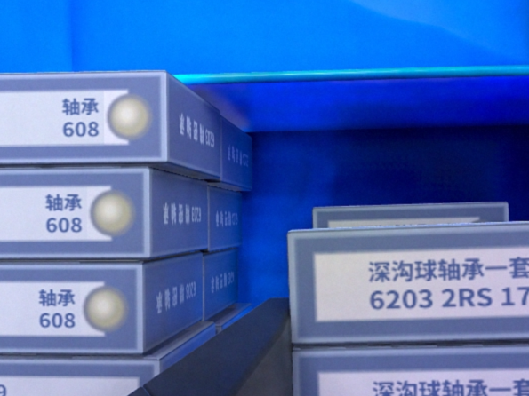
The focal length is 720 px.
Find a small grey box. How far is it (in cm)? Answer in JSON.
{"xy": [348, 272], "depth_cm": 9.9}
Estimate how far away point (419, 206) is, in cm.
16.6
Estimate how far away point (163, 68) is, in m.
0.215
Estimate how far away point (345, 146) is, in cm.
21.3
